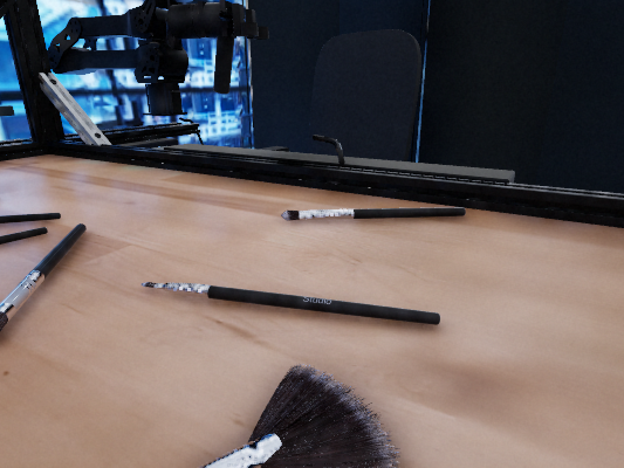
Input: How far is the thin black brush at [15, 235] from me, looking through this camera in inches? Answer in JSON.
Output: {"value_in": 10.6}
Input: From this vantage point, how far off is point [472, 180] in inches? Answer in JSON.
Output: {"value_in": 13.3}
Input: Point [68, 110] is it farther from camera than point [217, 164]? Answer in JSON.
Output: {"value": true}
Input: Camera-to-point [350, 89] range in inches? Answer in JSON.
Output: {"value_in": 61.6}
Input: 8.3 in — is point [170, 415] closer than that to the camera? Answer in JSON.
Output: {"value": true}
